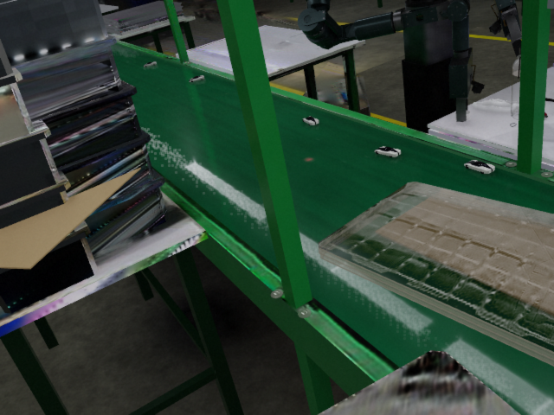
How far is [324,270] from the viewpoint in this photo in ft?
3.455

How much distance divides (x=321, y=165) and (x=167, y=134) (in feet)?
2.316

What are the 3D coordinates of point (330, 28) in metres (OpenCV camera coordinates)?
(0.135, -0.454, 1.357)

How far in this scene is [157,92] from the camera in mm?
2441

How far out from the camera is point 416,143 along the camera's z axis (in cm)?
146.8

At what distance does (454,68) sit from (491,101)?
0.234 meters

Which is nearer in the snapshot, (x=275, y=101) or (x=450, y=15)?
(x=450, y=15)

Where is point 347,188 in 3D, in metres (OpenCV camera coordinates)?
(0.175, -0.048, 1.325)

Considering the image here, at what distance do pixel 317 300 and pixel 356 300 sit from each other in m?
0.071

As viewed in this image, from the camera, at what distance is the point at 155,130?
6.496 feet

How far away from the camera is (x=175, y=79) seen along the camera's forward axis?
258.5 cm

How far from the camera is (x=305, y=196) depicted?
1327 mm

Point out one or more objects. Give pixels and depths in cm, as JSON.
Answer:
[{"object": "clear plastic tray", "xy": [395, 240], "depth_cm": 102.7}]

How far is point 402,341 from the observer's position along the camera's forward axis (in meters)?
0.852

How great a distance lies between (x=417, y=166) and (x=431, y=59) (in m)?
0.584

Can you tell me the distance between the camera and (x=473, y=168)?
1278 mm

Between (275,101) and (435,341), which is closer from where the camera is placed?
(435,341)

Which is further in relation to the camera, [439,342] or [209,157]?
[209,157]
